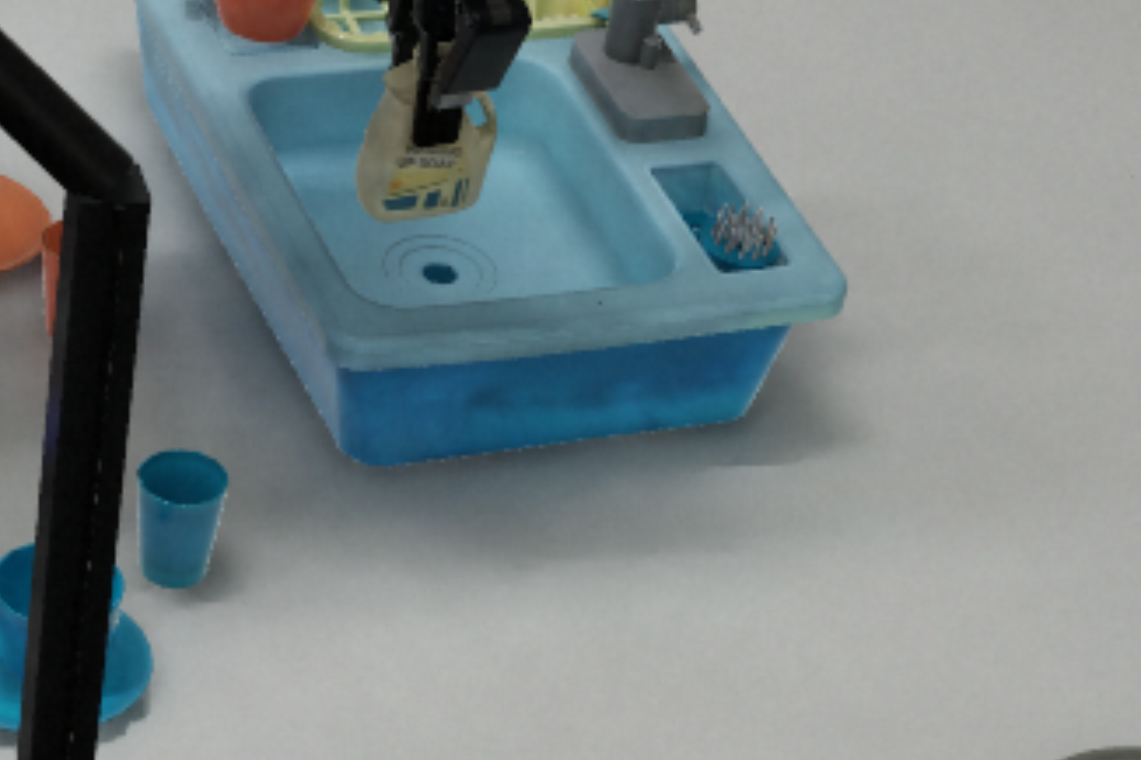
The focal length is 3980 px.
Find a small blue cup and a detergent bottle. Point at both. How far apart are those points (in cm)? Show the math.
Small blue cup: pixel (180, 502), depth ≈ 182.5 cm
Detergent bottle: pixel (414, 173), depth ≈ 180.7 cm
Offset across the image ≈ 18.6 cm
Depth offset = 182.5 - 180.7 = 1.8 cm
Distance = √(offset across the image² + depth offset²) = √(18.6² + 1.8²) = 18.7 cm
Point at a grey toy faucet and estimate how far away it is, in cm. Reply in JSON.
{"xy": [628, 82], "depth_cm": 202.0}
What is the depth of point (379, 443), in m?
1.898
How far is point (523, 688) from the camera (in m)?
1.804
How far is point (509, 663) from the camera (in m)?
1.816
